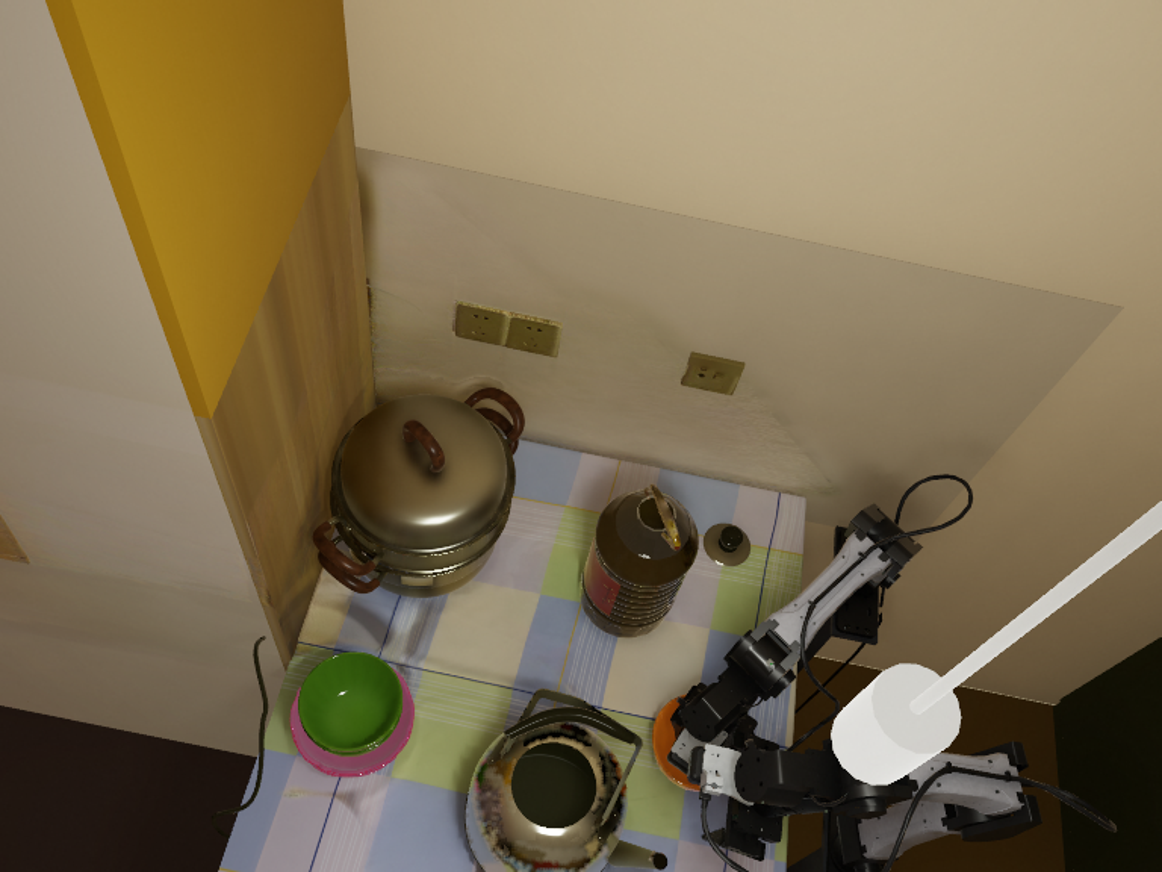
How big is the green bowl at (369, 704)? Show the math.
Actual size ≈ 14.9 cm
Edge pixels: (298, 701), (402, 701)
Apparent size = 402 - 298 = 104 px
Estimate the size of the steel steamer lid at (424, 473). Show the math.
Actual size ≈ 25.6 cm
Edge pixels: (337, 473), (509, 473)
Apparent size = 509 - 337 = 172 px
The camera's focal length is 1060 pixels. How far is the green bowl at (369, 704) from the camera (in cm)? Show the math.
Depth = focal length · actual size / apparent size = 1060 · 14.9 / 104 = 151.9 cm
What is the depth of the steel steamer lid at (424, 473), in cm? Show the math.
Depth = focal length · actual size / apparent size = 1060 · 25.6 / 172 = 157.8 cm
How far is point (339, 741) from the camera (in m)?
1.571
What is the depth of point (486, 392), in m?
1.720
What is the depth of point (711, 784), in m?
1.216
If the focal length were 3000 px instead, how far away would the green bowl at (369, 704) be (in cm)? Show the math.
Depth = focal length · actual size / apparent size = 3000 · 14.9 / 104 = 429.8 cm
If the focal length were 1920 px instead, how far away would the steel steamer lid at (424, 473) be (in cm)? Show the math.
Depth = focal length · actual size / apparent size = 1920 · 25.6 / 172 = 285.8 cm
